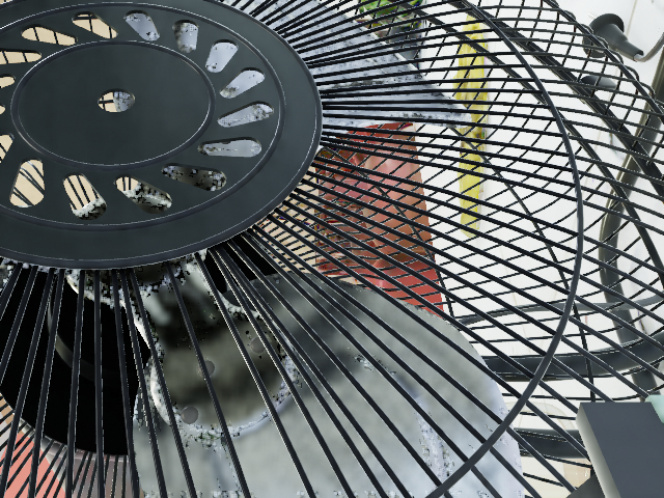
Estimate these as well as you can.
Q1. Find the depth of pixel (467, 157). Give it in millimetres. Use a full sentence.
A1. The distance between the camera and pixel (467, 157) comes out to 1006 millimetres.

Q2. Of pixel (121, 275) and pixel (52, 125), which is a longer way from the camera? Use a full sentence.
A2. Of pixel (121, 275) and pixel (52, 125), the one farther from the camera is pixel (52, 125).

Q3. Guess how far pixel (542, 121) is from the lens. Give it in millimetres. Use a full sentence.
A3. The scene depth at pixel (542, 121) is 694 millimetres.

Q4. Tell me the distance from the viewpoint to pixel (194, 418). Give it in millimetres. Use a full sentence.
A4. In camera coordinates, pixel (194, 418) has a depth of 199 millimetres.

